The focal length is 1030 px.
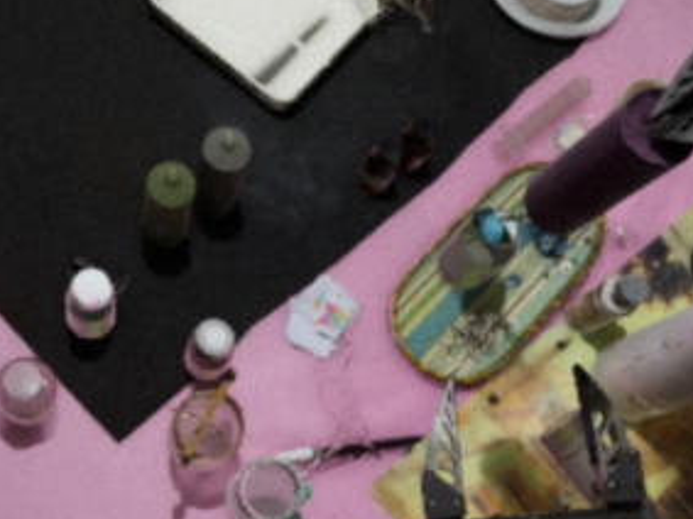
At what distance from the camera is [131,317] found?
831mm

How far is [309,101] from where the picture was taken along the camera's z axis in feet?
3.042

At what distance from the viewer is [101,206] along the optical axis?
853 millimetres

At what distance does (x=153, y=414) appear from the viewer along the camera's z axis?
2.660ft

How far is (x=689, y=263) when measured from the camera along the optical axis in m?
0.968

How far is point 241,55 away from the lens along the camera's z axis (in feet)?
3.029

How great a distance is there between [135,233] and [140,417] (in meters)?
0.154

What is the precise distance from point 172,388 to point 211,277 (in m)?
0.099

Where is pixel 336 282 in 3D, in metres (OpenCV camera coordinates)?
(-0.009, 0.020, 0.882)

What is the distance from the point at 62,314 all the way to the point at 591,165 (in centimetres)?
46.7

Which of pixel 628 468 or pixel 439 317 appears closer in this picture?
pixel 628 468

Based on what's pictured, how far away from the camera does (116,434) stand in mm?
799

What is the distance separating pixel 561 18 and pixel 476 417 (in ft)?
1.270

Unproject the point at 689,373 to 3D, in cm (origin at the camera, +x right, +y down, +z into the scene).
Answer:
(25.4, 8.5, 78.4)

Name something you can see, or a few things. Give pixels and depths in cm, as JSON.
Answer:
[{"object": "folded printed papers", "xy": [317, 329], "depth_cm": 85.9}, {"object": "purple candle", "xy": [606, 165], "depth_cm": 51.1}, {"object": "oval striped tray", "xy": [417, 290], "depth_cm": 89.1}]

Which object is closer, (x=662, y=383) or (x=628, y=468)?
(x=628, y=468)

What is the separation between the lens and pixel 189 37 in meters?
0.908

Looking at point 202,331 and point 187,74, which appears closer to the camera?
point 202,331
